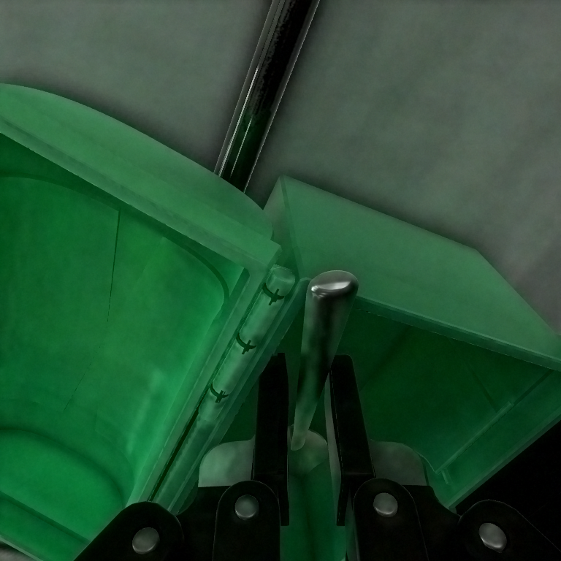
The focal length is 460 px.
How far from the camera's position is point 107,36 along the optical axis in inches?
4.23

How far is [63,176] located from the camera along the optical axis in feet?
0.389

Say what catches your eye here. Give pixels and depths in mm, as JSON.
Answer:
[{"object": "teaspoon", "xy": [332, 296], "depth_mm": 71}]

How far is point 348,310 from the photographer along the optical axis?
77mm

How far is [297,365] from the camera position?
0.566 ft

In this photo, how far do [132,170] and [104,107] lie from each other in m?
0.041

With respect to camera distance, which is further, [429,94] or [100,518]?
[100,518]

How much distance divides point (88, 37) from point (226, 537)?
0.112 m

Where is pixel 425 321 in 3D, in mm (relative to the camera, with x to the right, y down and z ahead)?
(28, 8, 88)

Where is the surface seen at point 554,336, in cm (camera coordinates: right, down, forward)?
(6.5, 1.3, 10.9)

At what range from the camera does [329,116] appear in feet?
0.404

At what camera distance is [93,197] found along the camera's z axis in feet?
0.398

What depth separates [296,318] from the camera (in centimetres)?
15.9

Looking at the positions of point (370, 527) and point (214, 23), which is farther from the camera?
point (214, 23)

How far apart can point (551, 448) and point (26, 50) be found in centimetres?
16.7

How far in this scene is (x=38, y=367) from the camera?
15.5 cm

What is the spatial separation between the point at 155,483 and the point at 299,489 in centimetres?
10.7

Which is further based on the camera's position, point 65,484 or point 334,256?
point 65,484
